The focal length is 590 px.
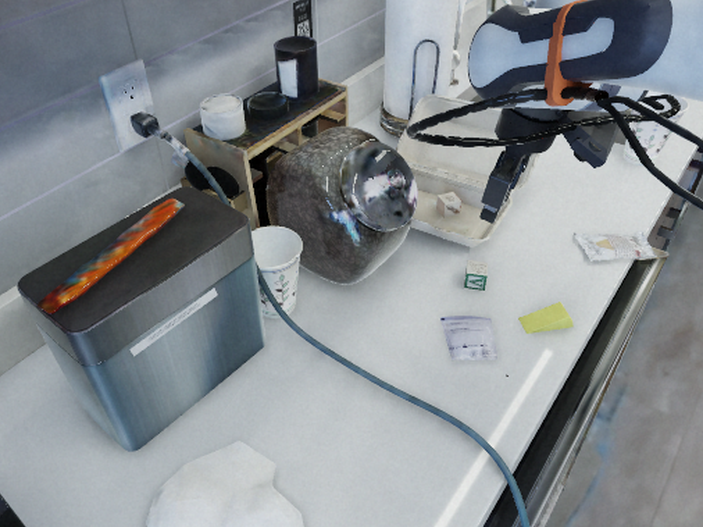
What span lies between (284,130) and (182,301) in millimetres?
359

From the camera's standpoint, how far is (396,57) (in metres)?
1.156

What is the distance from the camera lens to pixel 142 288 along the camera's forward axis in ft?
1.943

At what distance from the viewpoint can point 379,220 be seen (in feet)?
2.671

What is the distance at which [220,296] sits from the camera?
0.689m

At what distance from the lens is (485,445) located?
2.263 ft

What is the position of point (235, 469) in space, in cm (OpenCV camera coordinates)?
(-13.5, 23.6, 67.2)

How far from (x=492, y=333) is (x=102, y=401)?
511mm

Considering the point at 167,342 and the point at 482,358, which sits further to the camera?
the point at 482,358

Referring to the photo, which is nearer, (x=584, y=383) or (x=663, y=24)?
(x=663, y=24)

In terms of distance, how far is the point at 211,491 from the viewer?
64.0 cm

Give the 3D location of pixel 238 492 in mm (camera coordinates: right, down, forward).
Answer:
(-126, 253, 646)

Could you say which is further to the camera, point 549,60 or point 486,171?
point 486,171

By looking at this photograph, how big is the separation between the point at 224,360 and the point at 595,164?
509mm

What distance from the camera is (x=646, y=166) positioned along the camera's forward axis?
1.321 feet

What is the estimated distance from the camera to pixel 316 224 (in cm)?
84.3

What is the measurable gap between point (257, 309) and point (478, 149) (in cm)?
58.1
